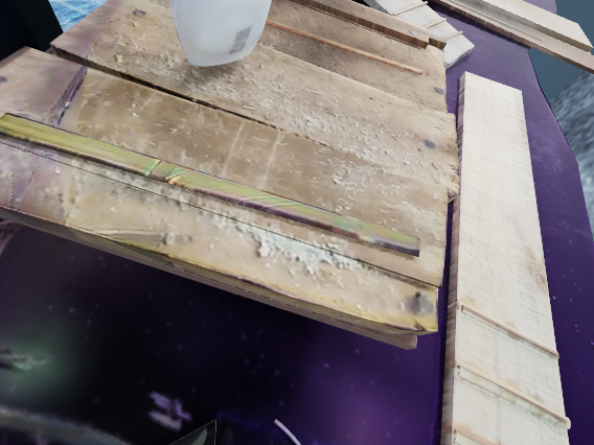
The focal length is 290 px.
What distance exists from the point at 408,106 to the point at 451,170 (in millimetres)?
52

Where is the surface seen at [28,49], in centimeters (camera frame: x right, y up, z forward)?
(-13.7, 8.8, 14.3)

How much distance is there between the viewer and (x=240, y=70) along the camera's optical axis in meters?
0.17

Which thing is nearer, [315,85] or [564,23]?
[315,85]

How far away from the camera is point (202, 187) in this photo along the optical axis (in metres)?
0.12

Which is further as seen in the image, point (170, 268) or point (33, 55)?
point (33, 55)

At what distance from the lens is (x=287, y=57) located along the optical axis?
184 millimetres

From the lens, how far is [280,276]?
11.2 cm

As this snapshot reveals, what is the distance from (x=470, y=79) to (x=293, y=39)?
0.817 ft

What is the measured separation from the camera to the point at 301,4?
225 millimetres

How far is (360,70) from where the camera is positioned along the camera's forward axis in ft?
0.65

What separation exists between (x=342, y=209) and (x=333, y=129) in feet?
0.17

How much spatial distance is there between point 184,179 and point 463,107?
0.31 meters

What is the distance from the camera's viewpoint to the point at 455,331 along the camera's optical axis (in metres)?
0.19

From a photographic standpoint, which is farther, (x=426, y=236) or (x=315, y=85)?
(x=315, y=85)

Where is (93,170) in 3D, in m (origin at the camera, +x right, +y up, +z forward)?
(-0.083, 0.021, 0.116)

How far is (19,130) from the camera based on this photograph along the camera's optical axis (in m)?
0.12
